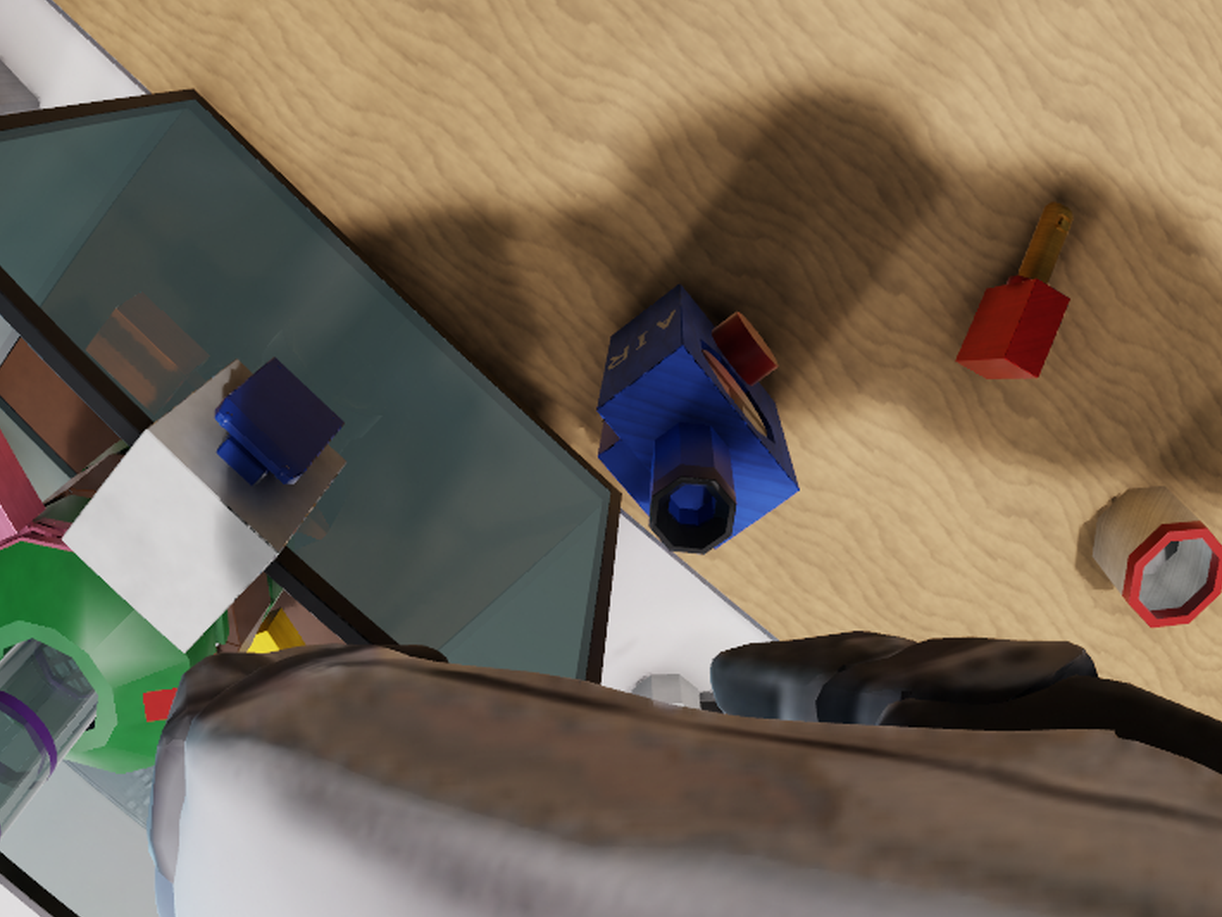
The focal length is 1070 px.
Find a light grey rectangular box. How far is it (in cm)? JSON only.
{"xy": [266, 428], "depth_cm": 19.0}
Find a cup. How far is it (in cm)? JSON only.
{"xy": [1138, 524], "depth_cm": 31.7}
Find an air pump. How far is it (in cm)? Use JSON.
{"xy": [690, 428], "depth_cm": 26.4}
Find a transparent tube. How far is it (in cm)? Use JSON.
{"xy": [14, 712], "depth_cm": 18.0}
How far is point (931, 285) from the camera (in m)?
0.32
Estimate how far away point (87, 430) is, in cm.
35.2
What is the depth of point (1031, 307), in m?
0.29
